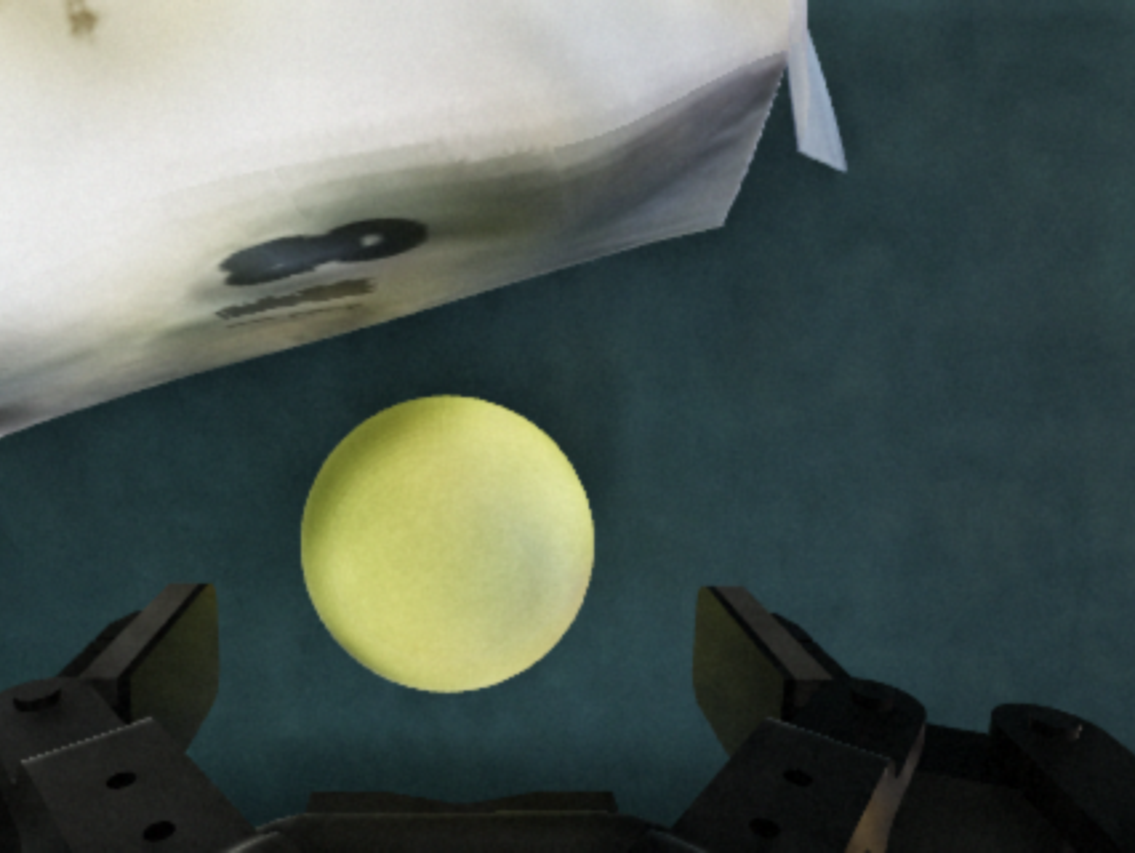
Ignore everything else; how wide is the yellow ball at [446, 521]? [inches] 2.4in
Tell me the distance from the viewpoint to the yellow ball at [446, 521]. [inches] 6.0in
